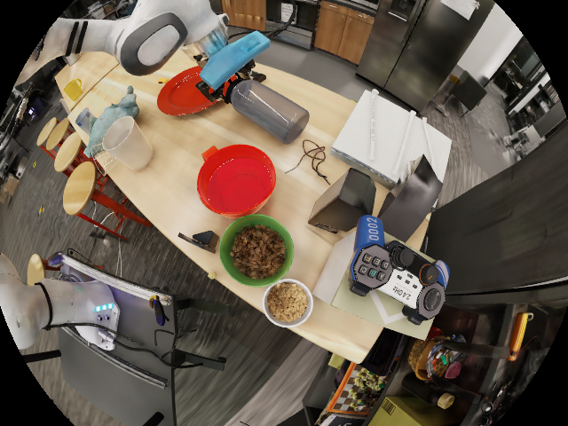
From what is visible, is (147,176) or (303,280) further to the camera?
(147,176)

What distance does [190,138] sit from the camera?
0.464m

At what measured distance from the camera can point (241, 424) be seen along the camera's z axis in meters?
0.935

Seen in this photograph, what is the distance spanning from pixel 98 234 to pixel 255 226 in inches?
73.34

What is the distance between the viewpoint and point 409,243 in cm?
39.8

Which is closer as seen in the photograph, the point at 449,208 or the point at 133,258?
the point at 449,208

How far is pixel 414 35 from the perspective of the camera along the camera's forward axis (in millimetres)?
1124

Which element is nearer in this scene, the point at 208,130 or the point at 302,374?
the point at 208,130

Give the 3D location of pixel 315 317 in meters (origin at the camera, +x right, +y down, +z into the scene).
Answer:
(0.059, 0.196, 0.351)

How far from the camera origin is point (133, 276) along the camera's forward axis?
1.238m

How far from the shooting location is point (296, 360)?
3.742 feet

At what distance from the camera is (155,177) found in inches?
16.89

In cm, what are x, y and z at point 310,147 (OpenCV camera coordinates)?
(6.1, -15.2, 46.1)

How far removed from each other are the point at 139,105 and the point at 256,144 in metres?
0.477

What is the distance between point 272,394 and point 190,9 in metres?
1.799

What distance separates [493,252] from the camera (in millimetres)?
335

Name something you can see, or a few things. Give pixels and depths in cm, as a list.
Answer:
- wrapped straw (372,150): 41.0 cm
- water bottle (266,104): 38.8 cm
- green bowl (267,221): 35.4 cm
- red bowl (238,185): 38.1 cm

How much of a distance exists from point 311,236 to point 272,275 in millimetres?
109
